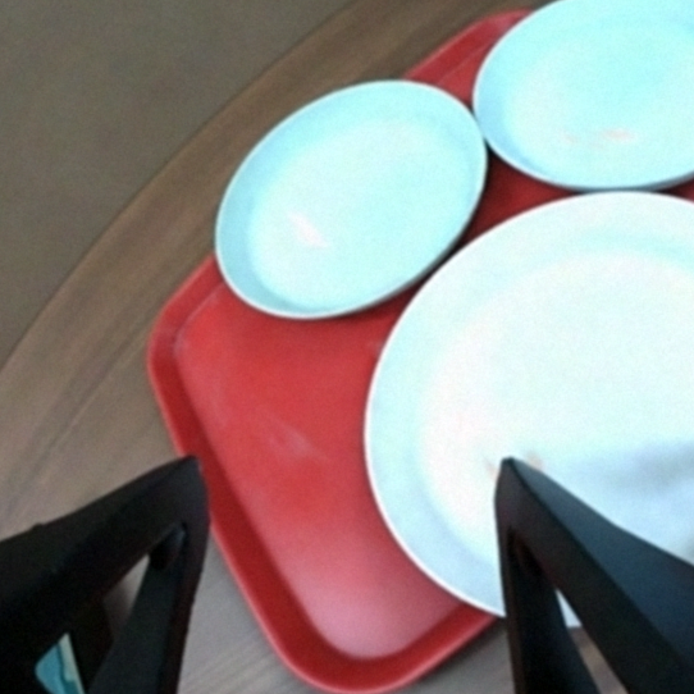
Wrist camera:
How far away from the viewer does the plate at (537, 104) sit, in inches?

It's about 10.6 in away.

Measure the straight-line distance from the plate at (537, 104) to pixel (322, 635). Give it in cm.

Estimated: 32.4 cm.

